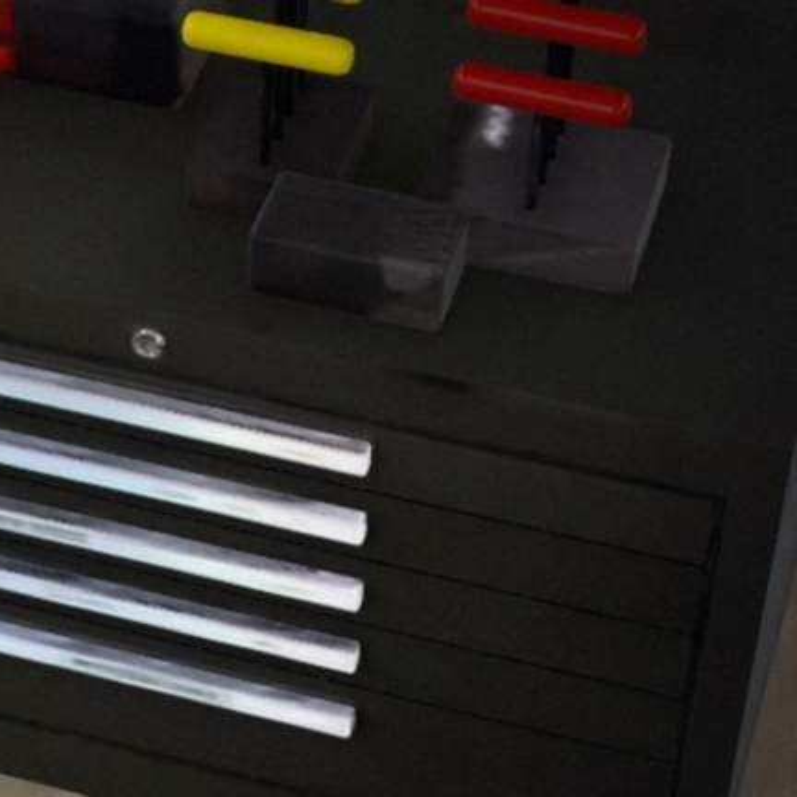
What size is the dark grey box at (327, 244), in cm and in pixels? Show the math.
Actual size: about 11.5 cm
Endpoints: (253, 229), (463, 273)
Size in pixels = sqrt((463 - 253)^2 + (273 - 229)^2) = 215 px
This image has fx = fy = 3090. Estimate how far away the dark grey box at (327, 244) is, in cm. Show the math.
Depth = focal length * actual size / size in pixels = 3090 * 11.5 / 215 = 165.3 cm
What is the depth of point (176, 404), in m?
1.677
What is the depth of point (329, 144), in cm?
170.2
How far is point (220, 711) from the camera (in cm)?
183.9
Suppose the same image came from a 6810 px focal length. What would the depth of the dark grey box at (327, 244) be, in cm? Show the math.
Depth = focal length * actual size / size in pixels = 6810 * 11.5 / 215 = 364.3 cm
